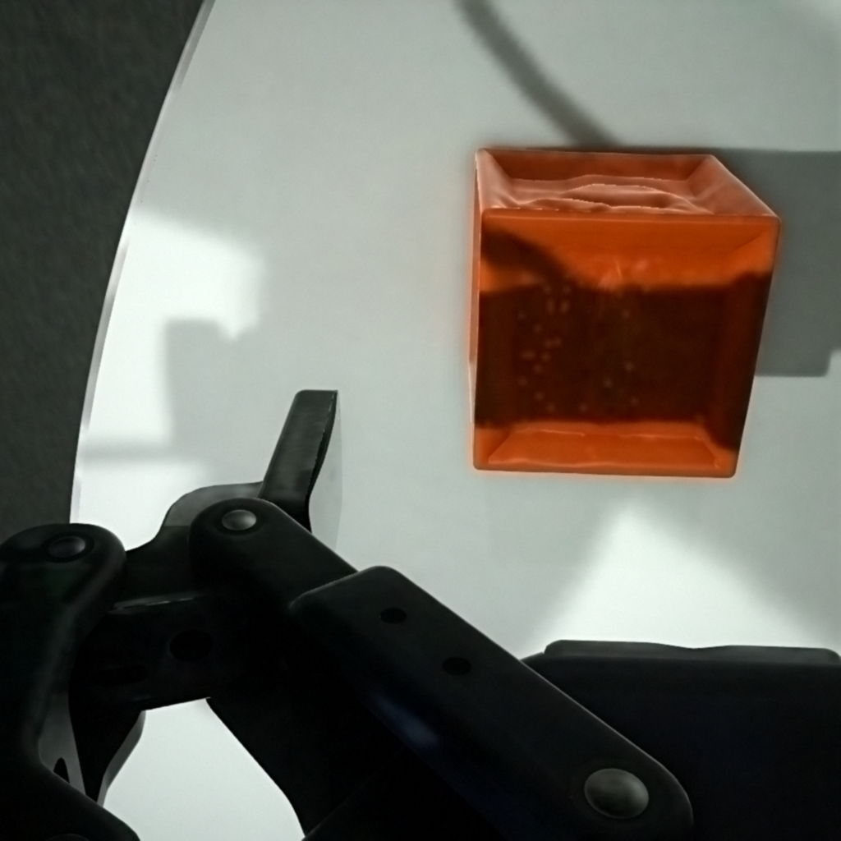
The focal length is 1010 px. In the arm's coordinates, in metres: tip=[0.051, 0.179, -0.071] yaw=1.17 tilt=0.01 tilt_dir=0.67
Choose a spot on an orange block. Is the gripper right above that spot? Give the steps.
Orange block: pixel (565, 269)
Spot straight below the gripper: (581, 354)
Error right in the picture ≈ -0.005 m
Error up in the picture ≈ 0.016 m
Picture right, in the arm's axes = (cos(yaw), sin(yaw)) = (cos(1.17), sin(1.17)) = (0.390, 0.921)
Picture up, in the arm's axes = (-sin(yaw), cos(yaw)) = (-0.921, 0.390)
Move = error right * picture right + error up * picture up = -0.005 * (0.390, 0.921) + 0.016 * (-0.921, 0.390) = (-0.017, 0.002) m
Target = tip + move = (0.051, 0.179) + (-0.017, 0.002) = (0.034, 0.181) m
Distance to move = sqrt((-0.017)^2 + 0.002^2) = 0.017 m
Lined up (within 0.02 m)? 0.017 < 0.02, so yes
